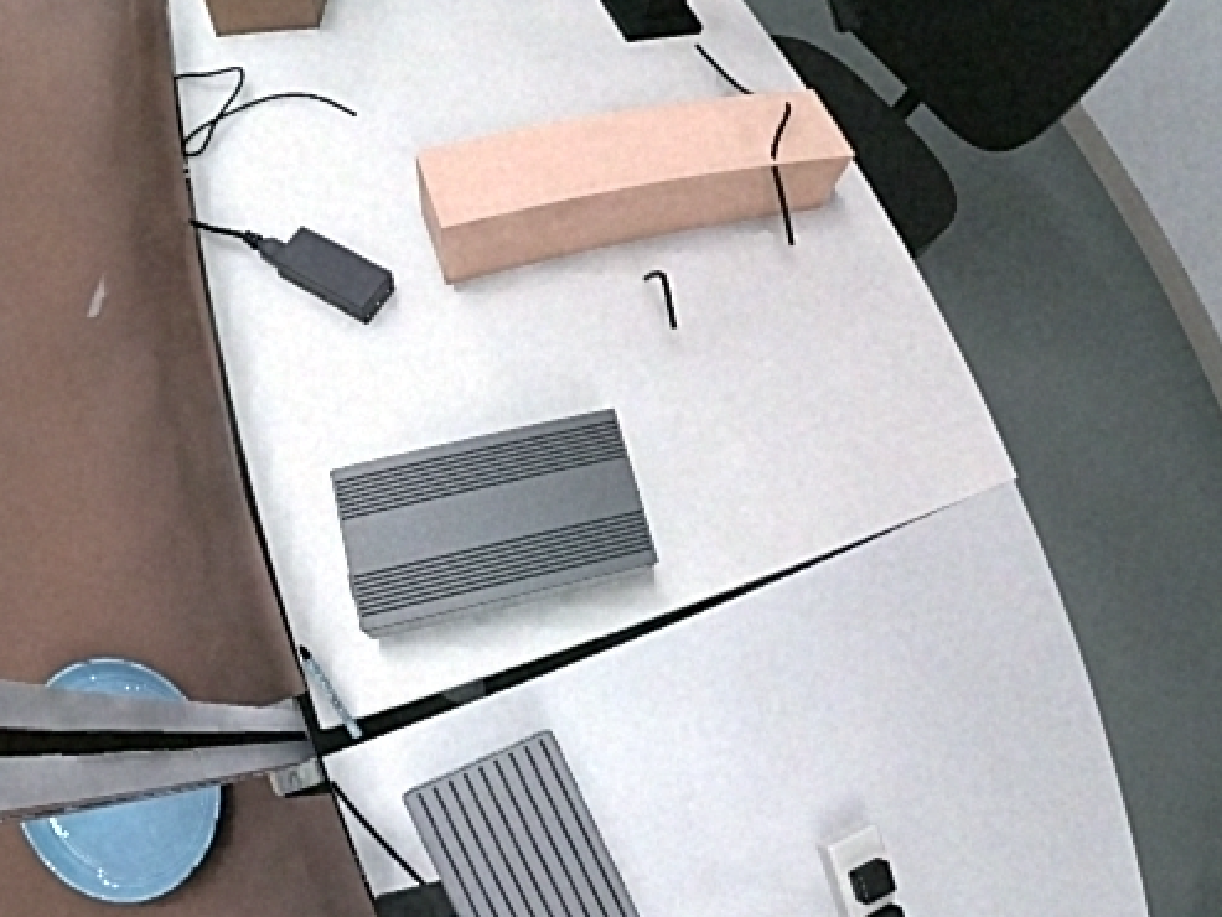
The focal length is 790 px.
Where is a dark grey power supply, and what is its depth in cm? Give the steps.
Location: (516, 496)
Edge pixels: (344, 556), (636, 488)
Size in pixels = √((636 − 344)² + (556 − 488)²) = 300 px
Real size ≈ 22.5 cm
Depth = focal length × real size / size in pixels = 790 × 22.5 / 300 = 59.2 cm
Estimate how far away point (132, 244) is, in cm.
67.7
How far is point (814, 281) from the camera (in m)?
0.72
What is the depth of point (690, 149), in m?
0.64
